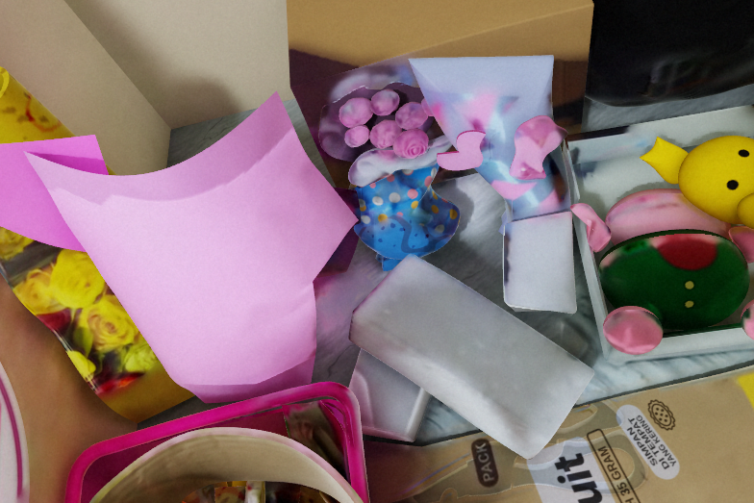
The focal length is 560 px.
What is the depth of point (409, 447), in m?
0.457
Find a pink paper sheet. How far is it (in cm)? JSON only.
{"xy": [172, 250], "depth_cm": 32.6}
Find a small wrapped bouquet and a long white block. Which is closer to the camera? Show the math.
Small wrapped bouquet: pixel (371, 119), depth ≈ 47.4 cm
Long white block: pixel (490, 355), depth ≈ 41.6 cm
Depths: 41.6 < 47.4
Closer: long white block
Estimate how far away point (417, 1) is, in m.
0.471
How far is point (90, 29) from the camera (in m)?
0.584
